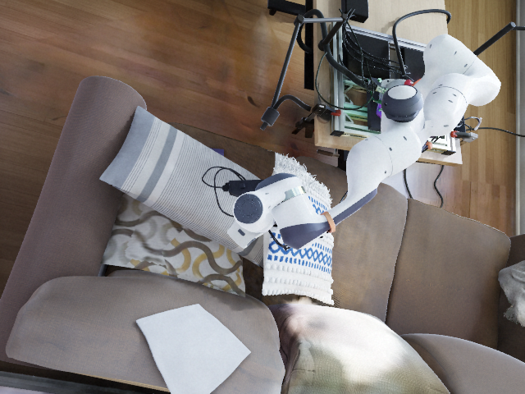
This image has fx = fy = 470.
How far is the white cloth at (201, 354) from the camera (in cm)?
121.2
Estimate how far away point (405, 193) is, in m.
2.592
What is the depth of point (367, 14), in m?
1.819
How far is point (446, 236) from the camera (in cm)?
201.3
